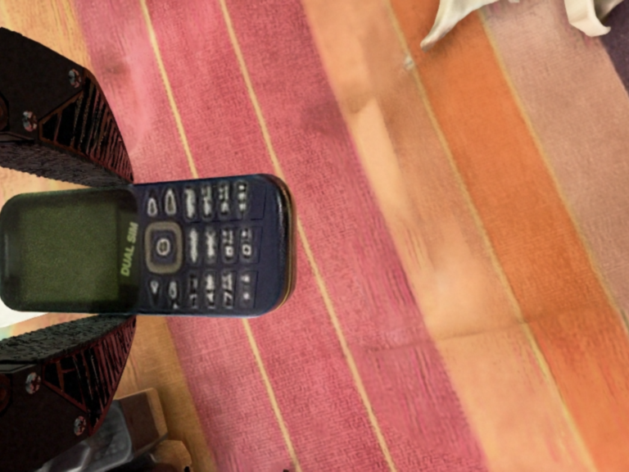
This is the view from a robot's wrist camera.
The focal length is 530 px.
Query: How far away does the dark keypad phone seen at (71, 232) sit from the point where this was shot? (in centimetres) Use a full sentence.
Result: In this image, the depth of the dark keypad phone seen at (71, 232) is roughly 18.7 cm.
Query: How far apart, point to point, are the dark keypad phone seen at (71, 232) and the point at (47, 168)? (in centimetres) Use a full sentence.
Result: Measured point to point, the dark keypad phone seen at (71, 232) and the point at (47, 168) are 3.8 cm apart.
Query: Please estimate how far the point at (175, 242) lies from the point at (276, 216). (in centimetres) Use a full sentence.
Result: distance from the point at (175, 242) to the point at (276, 216) is roughly 3.6 cm
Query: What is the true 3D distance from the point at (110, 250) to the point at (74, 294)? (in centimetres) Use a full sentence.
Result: Measured point to point, the point at (110, 250) and the point at (74, 294) are 2.1 cm apart.
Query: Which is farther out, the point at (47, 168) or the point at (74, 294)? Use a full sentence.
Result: In terms of distance to the camera, between the point at (47, 168) and the point at (74, 294) the larger belongs to the point at (74, 294).
